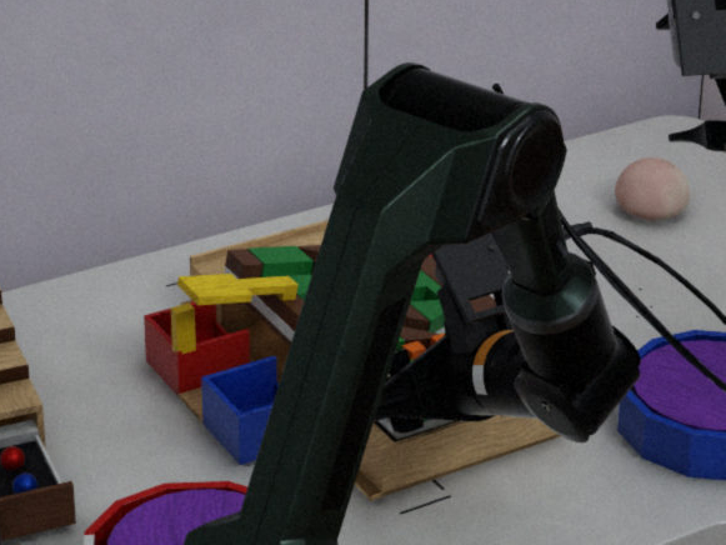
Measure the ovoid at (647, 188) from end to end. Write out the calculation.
True size ≈ 6.8 cm
Edges: (615, 188), (689, 188)
Size in pixels = 689 − 615 = 74 px
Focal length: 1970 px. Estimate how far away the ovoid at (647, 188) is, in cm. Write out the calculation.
Distance from the camera = focal length × true size ÷ size in pixels = 1970 × 6.8 ÷ 74 = 181.0 cm
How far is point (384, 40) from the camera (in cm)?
184.4
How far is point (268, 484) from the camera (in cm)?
100.9
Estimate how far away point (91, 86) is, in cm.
170.1
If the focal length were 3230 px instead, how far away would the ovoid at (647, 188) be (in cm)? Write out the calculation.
Distance from the camera = focal length × true size ÷ size in pixels = 3230 × 6.8 ÷ 74 = 296.8 cm
